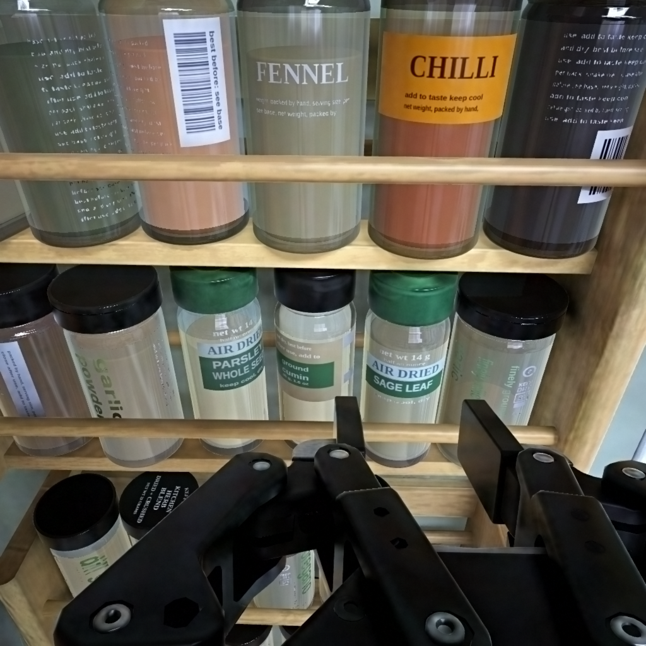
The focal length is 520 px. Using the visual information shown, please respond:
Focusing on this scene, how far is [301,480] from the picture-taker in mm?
123

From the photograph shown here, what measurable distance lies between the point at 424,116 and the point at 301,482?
0.126m

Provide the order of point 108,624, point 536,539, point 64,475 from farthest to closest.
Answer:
1. point 64,475
2. point 536,539
3. point 108,624

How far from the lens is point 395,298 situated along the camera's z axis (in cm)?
22.7

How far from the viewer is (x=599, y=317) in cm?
21.8

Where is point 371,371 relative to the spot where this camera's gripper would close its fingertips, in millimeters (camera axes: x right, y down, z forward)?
(-4, -9, 85)

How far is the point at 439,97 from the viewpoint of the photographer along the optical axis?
0.564 ft

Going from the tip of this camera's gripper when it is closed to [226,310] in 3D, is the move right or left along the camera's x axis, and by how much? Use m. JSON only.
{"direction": "left", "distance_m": 0.072}

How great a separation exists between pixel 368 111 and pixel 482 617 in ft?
0.736

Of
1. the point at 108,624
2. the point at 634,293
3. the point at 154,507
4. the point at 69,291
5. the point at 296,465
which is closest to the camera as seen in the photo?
the point at 108,624

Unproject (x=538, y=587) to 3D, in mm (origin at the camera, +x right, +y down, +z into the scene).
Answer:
(36, 44, 88)

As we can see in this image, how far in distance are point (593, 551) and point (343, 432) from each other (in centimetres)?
6.9

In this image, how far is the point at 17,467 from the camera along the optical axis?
298 mm

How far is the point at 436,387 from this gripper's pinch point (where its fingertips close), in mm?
92

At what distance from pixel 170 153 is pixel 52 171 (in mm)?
41

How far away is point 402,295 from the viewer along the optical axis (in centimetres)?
22.5

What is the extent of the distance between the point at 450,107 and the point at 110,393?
19.5 centimetres

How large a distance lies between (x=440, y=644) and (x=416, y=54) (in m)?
0.163

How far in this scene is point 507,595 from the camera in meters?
0.086

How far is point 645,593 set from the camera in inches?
3.06

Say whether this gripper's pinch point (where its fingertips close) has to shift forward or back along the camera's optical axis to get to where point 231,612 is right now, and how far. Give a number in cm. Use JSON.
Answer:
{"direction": "back", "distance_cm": 6.8}

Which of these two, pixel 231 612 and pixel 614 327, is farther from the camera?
pixel 614 327

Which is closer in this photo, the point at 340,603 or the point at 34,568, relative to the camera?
the point at 340,603

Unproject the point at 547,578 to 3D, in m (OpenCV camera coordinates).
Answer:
(0.039, 0.044, 0.090)

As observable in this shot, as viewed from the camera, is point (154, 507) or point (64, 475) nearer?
point (154, 507)

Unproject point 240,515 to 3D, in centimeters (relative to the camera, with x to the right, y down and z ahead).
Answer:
(-1.6, 3.8, 10.5)

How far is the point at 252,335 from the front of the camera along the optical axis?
0.839 feet
